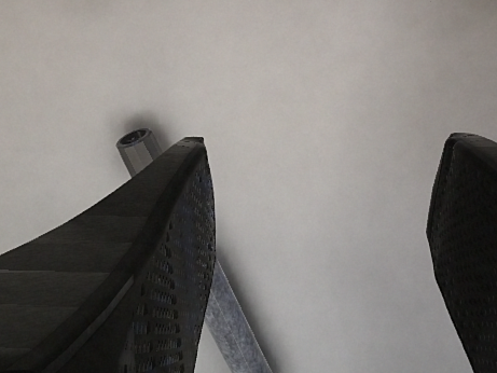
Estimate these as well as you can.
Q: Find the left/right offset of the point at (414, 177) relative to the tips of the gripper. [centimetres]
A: The left/right gap between the gripper fingers and the point at (414, 177) measures 3.8 centimeters right.
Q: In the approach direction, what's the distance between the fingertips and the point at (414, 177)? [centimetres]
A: The approach-axis offset between the TCP and the point at (414, 177) is 7.8 centimeters.
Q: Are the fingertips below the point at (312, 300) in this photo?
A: No.
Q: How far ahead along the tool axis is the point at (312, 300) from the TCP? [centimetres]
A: The forward distance from the fingertips along the gripper's axis to the point at (312, 300) is 8.0 centimeters.
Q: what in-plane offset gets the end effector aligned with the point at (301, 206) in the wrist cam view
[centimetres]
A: In the plane at right angles to the fingers, the tool must move to align with the point at (301, 206) by 0.1 centimeters left and 5.5 centimeters down.
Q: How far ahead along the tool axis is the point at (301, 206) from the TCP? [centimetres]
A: Measured along the approach axis, the fingertips are short of the point at (301, 206) by 7.9 centimeters.
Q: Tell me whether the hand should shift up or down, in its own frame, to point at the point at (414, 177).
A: In the end effector's frame, the vertical direction toward the point at (414, 177) is down.
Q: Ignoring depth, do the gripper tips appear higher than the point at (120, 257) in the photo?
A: Yes.
